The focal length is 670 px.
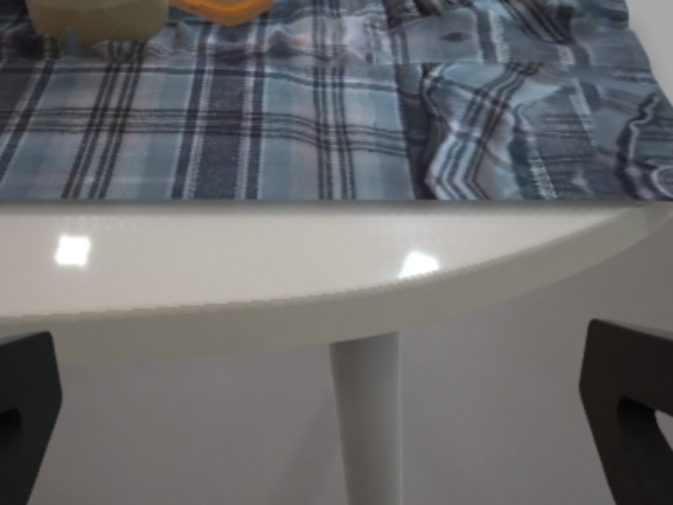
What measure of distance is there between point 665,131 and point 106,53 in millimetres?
279

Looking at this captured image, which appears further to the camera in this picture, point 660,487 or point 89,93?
point 89,93

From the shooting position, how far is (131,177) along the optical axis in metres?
0.28

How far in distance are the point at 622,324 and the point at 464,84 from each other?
257 millimetres

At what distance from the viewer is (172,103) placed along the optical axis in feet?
1.05

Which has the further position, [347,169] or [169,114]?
[169,114]

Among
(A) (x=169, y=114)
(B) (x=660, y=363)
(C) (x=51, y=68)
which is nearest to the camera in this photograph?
(B) (x=660, y=363)

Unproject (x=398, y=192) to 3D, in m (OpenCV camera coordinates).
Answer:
(0.026, -0.025, 0.280)

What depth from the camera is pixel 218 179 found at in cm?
28.2

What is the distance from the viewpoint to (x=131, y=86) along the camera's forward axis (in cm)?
32.8

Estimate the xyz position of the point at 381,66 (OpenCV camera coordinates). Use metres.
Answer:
(0.024, -0.097, 0.352)

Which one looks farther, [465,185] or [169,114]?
[169,114]

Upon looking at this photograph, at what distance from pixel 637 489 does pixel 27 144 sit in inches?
10.96

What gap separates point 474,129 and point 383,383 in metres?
0.21

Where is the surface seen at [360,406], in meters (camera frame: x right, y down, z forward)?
(0.017, 0.107, 0.470)

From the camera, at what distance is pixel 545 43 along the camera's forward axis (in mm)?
370

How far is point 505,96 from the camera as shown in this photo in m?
0.33

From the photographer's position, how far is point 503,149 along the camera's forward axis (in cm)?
30.4

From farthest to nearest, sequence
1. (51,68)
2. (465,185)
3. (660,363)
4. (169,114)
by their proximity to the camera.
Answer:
(51,68)
(169,114)
(465,185)
(660,363)

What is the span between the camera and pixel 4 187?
273mm

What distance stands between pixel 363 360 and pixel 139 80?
219mm

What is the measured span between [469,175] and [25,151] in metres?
0.19

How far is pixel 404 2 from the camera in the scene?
38.6cm
